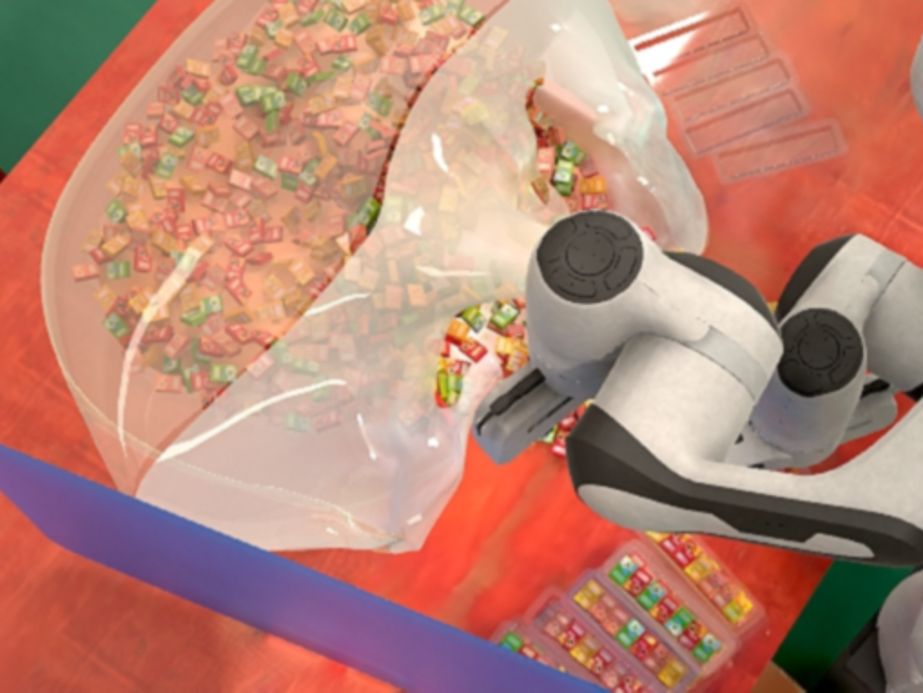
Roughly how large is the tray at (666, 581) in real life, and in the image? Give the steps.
Real span: about 13.8 cm
Edges: (609, 556), (723, 660)
Span in the image = sqrt((723 - 609)^2 + (660 - 556)^2) = 154 px
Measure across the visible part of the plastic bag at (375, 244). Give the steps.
Real span: about 47.3 cm
Edges: (169, 47), (500, 364)
Span in the image = sqrt((500 - 169)^2 + (364 - 47)^2) = 458 px
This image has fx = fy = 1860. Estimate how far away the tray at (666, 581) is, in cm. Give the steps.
Distance = focal length * real span / span in the image = 1860 * 13.8 / 154 = 166.7 cm
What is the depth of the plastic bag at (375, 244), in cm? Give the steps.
Distance = focal length * real span / span in the image = 1860 * 47.3 / 458 = 192.1 cm
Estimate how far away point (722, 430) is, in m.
1.22
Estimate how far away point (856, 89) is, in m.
1.94
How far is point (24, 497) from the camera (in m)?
1.59
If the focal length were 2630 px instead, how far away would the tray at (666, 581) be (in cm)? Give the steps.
Distance = focal length * real span / span in the image = 2630 * 13.8 / 154 = 235.7 cm
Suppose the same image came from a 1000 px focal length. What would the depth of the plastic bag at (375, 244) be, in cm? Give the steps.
Distance = focal length * real span / span in the image = 1000 * 47.3 / 458 = 103.3 cm
